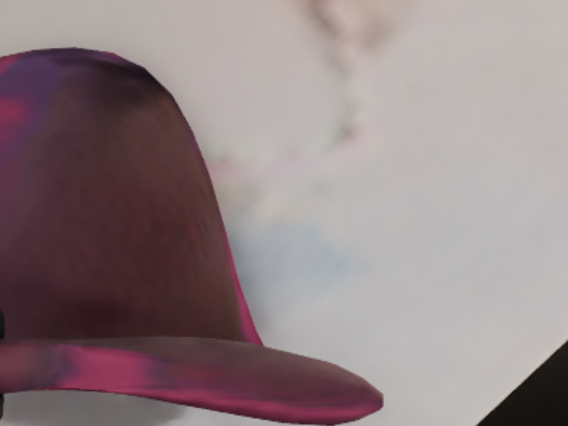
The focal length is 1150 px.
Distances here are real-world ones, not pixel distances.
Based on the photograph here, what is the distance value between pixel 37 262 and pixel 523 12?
0.136 metres

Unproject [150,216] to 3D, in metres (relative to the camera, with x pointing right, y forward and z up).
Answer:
(-0.033, 0.289, -0.001)

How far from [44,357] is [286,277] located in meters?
0.097

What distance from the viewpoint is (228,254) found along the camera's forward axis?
288mm

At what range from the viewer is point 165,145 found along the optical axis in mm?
292

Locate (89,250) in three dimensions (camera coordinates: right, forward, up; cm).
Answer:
(-4.7, 28.9, -0.9)

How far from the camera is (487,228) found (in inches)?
11.18

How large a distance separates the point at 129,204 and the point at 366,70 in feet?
0.223

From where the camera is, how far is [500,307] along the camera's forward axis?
0.282 metres

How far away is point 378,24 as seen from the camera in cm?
29.2

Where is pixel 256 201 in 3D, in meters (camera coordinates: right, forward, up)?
(-0.007, 0.292, 0.003)

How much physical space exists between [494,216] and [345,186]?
0.125 feet

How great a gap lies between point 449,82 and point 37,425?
0.135 m

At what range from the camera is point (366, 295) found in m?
0.287

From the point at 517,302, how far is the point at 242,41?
3.77 inches

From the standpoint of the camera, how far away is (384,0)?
29.2 centimetres

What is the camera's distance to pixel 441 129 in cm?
28.8

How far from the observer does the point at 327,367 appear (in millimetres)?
236
